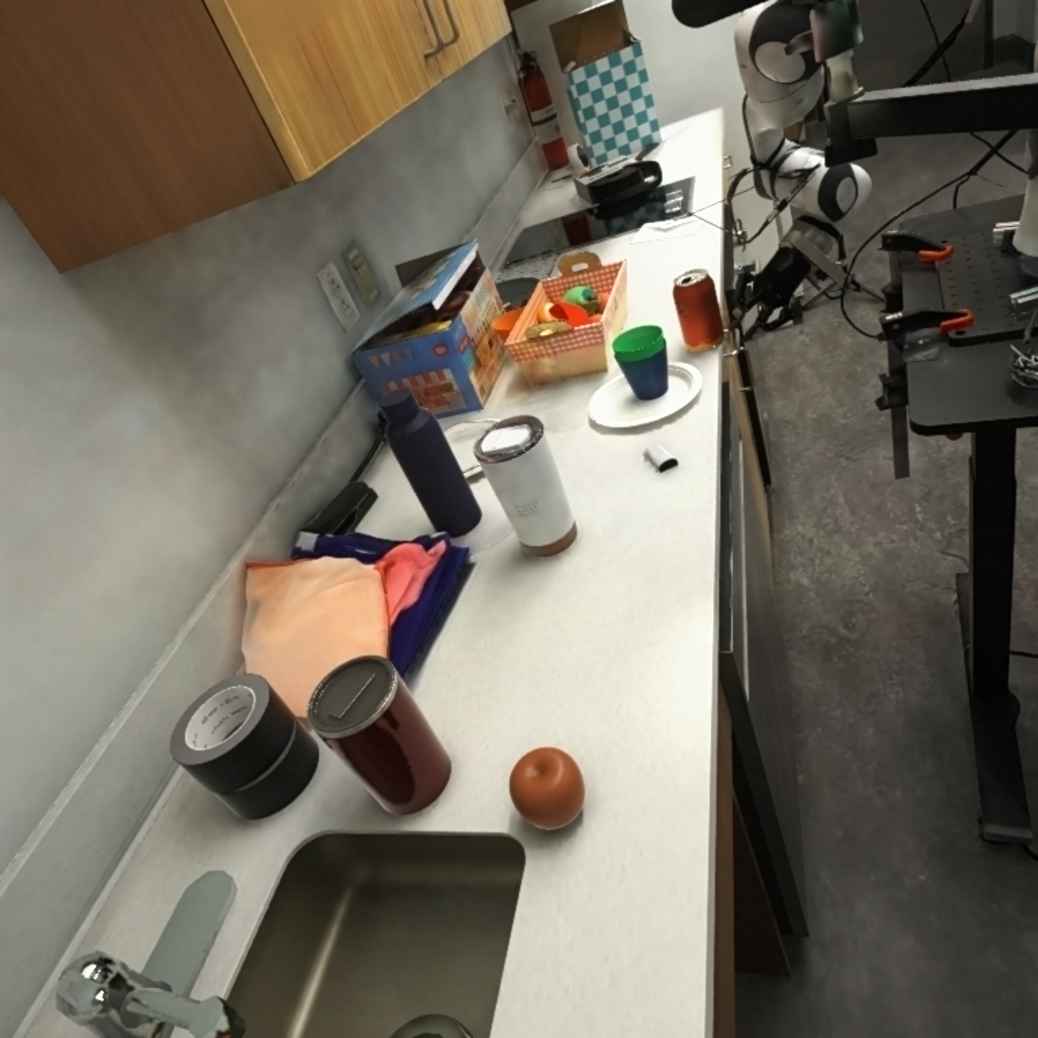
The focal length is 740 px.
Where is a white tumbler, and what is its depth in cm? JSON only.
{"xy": [533, 503], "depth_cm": 88.5}
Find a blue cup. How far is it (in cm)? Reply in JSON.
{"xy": [644, 387], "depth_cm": 113.3}
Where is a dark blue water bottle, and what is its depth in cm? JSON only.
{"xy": [430, 483], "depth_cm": 98.8}
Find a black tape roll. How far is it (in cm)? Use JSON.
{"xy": [249, 754], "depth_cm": 73.3}
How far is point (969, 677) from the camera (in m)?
1.473
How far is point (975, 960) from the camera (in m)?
1.187
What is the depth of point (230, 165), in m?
0.713
